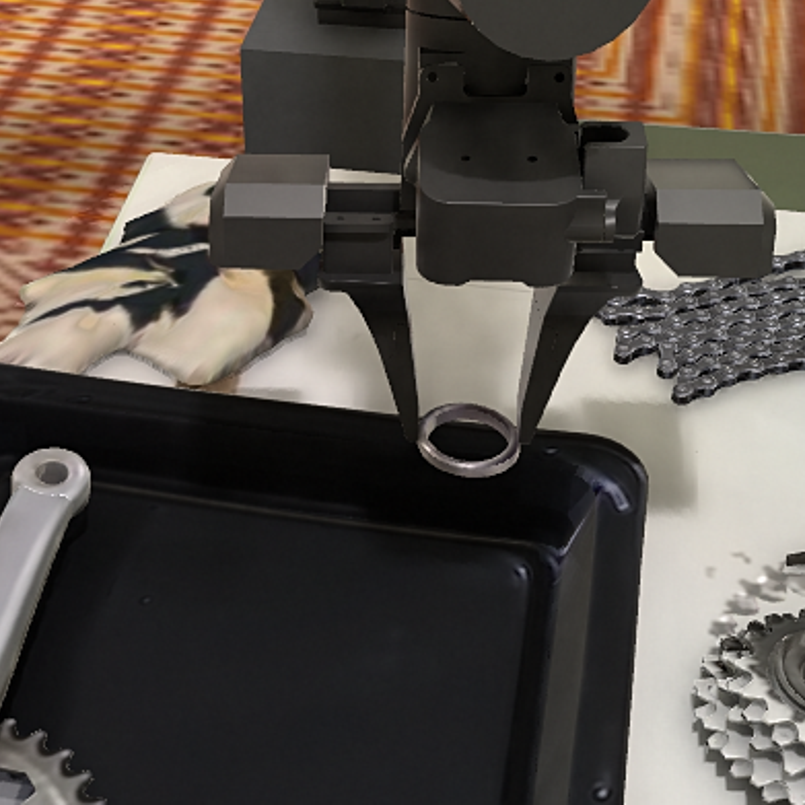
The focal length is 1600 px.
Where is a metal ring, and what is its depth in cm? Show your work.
Location: (453, 464)
Edge pixels: (418, 440), (518, 440)
Apparent size = 518 - 418 = 100 px
Real size ~ 3.6 cm
Depth = focal length * real size / apparent size = 1600 * 3.6 / 100 = 57.6 cm
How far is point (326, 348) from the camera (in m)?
0.741
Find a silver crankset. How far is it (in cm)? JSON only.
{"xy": [25, 536], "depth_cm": 60.8}
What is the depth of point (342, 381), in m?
0.722
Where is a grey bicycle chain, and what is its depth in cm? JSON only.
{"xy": [709, 351], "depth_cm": 71.3}
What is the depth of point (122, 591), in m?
0.623
